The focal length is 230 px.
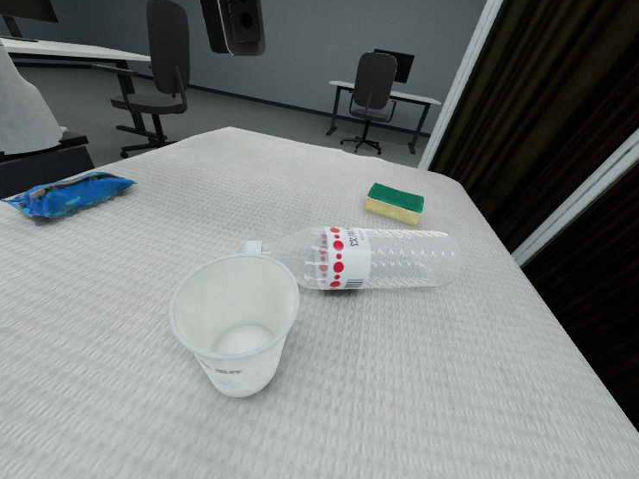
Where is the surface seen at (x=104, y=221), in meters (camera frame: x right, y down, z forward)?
(-0.268, -0.024, 0.283)

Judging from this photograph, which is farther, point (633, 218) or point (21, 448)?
point (633, 218)

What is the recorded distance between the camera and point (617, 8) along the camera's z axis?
466 millimetres

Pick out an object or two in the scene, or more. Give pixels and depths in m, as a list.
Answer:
- blue packet [104,182]: 0.309 m
- white paper cup [240,356]: 0.106 m
- clear plastic bottle [339,255]: 0.210 m

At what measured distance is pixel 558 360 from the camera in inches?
8.92

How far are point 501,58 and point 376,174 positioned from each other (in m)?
0.566

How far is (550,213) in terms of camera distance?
609 mm

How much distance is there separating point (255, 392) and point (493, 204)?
0.804 meters

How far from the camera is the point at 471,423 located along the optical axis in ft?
0.566

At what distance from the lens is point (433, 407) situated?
6.97 inches

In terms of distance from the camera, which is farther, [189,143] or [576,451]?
[189,143]

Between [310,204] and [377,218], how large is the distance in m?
0.116

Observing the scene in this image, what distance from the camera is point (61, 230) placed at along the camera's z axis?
0.261m

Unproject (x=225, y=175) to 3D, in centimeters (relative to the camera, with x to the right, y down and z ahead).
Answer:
(-17.8, -12.3, 43.3)

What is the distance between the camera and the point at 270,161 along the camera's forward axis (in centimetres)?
52.6

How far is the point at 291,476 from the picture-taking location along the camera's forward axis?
0.136m

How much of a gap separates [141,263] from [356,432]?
252mm

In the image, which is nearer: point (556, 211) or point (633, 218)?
point (633, 218)
